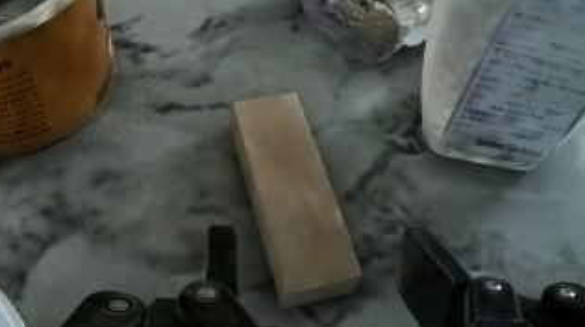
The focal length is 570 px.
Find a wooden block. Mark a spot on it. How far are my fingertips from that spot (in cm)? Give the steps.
Where the fingertips would meet: pixel (316, 250), depth ≈ 16.7 cm
Wooden block: pixel (269, 128), depth ≈ 20.0 cm
Ahead = object depth - fingertip depth = 20.0 - 16.7 = 3.3 cm
Right of the fingertips ≈ -1.1 cm
Down from the fingertips ≈ -3.8 cm
Total distance = √(ahead² + right² + down²) = √(3.3² + (-1.1)² + (-3.8)²) = 5.2 cm
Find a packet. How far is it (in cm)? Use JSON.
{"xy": [373, 13], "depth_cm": 23.8}
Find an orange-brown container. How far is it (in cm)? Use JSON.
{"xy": [0, 4], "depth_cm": 22.1}
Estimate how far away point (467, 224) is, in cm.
19.5
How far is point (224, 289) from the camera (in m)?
0.118
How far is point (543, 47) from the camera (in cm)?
15.4
